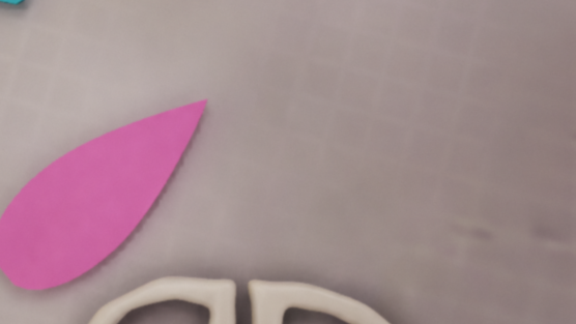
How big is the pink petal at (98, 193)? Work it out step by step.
Real span ~ 6.3 cm
Endpoints: (3, 272), (205, 106)
Span in the image = sqrt((205 - 3)**2 + (272 - 106)**2) = 261 px
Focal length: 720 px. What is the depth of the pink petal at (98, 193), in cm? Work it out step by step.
Depth = focal length * real span / span in the image = 720 * 6.3 / 261 = 17.4 cm
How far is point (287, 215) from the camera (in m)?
0.18
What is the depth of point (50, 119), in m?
0.18
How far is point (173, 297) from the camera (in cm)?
16.4
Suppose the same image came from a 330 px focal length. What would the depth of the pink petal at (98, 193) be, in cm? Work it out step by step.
Depth = focal length * real span / span in the image = 330 * 6.3 / 261 = 8.0 cm
